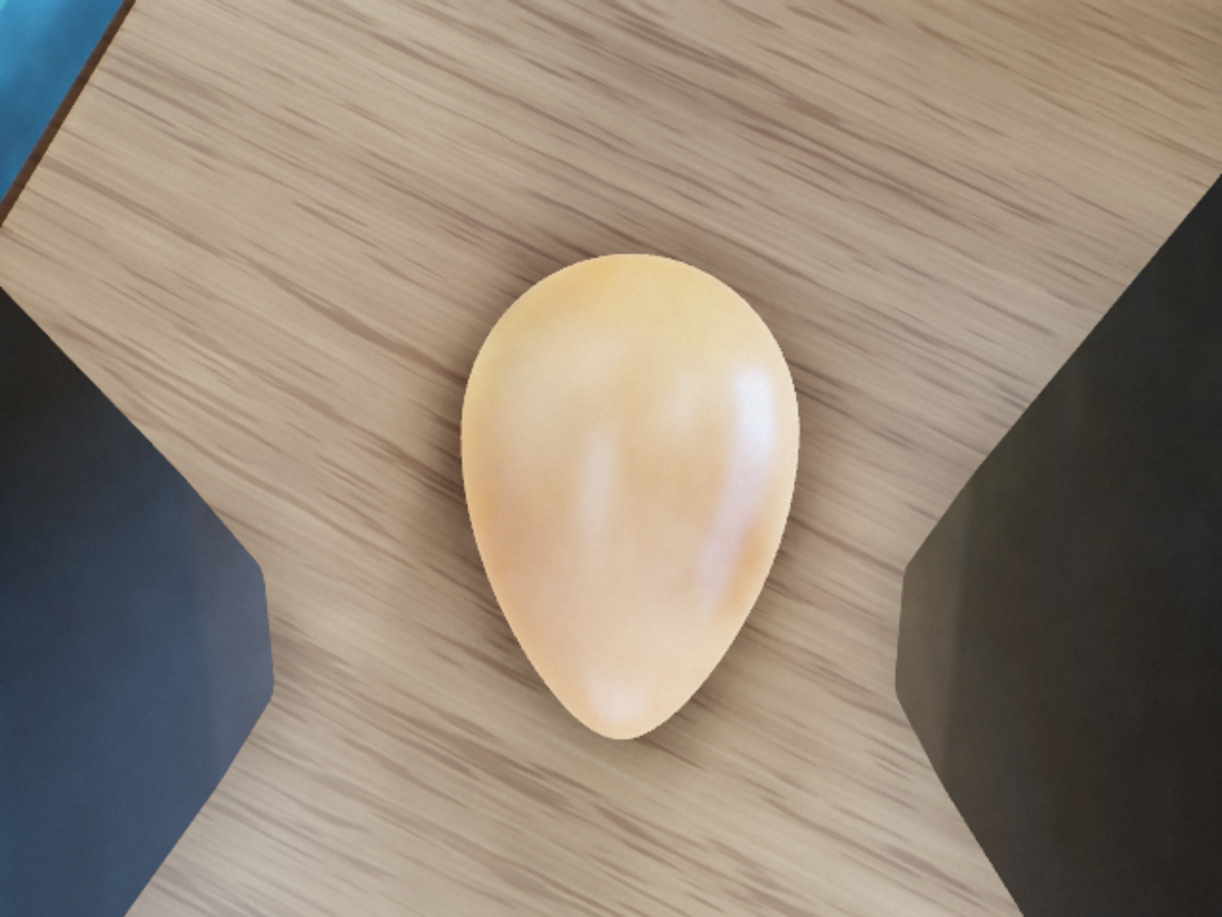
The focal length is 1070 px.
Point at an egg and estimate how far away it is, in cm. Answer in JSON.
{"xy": [615, 497], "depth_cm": 8.6}
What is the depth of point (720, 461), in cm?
8.8
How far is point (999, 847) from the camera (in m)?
0.069
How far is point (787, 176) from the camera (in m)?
0.121
